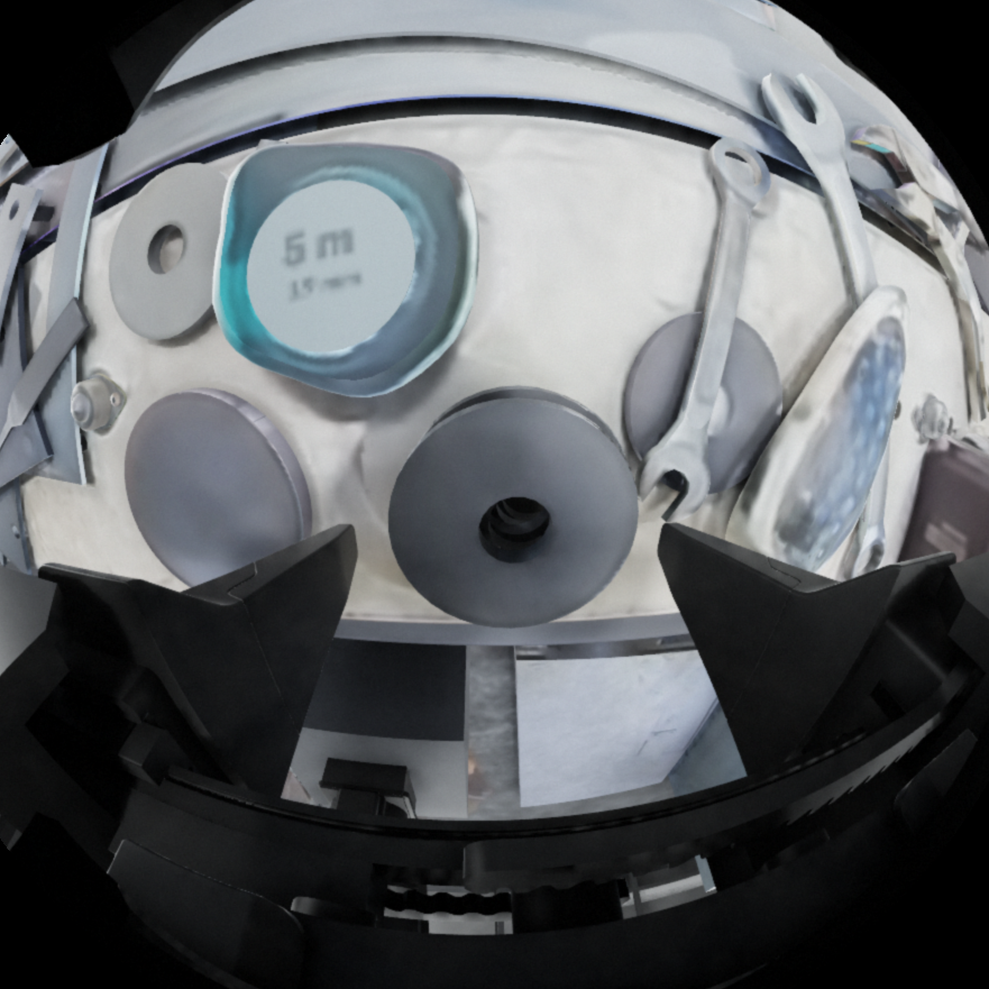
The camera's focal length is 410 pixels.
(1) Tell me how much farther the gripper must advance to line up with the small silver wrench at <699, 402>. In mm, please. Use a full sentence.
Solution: In the pointing direction, the distance still to close between the jaws and the small silver wrench at <699, 402> is 28 mm.
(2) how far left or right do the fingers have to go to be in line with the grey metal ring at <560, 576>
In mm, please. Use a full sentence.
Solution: The sideways correction needed to align the end effector with the grey metal ring at <560, 576> is 16 mm to the right.
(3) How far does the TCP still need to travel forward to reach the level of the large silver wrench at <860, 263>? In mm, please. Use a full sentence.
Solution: Along the gripper's pointing direction, the large silver wrench at <860, 263> lies ahead of the fingertips by 35 mm.
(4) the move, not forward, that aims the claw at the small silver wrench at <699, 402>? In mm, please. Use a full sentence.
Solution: The end effector points straight at the small silver wrench at <699, 402> after shifting 67 mm to the right and 37 mm up.
